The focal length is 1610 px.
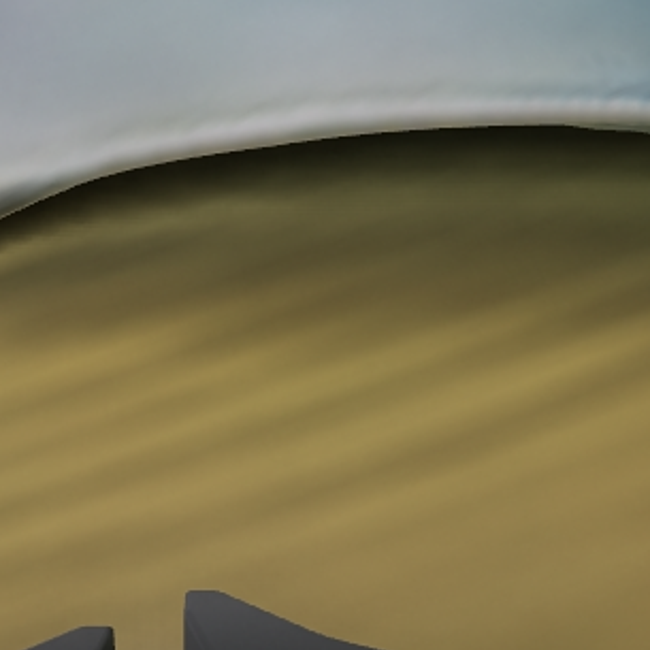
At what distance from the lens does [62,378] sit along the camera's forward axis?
0.152 meters

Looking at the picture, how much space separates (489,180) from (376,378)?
2.6 centimetres

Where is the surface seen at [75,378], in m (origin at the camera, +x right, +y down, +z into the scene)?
(-0.024, 0.005, 0.152)

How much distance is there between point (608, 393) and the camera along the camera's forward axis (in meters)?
0.148

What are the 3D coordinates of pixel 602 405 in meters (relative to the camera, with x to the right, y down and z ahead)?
(0.025, 0.007, 0.147)

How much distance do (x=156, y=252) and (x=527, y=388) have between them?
3.9 centimetres

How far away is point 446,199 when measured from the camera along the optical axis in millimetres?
162

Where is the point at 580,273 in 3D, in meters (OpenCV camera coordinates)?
(0.024, -0.005, 0.156)

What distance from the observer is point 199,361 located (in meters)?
0.152

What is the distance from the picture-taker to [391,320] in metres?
0.154

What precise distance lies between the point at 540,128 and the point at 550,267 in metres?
0.018

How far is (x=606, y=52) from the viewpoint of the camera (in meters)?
0.155

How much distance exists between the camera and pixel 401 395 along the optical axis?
14.9cm

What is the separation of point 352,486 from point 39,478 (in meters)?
0.029

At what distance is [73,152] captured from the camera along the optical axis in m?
0.157

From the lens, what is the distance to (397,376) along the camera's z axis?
150 millimetres

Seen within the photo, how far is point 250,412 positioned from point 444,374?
1.8 cm
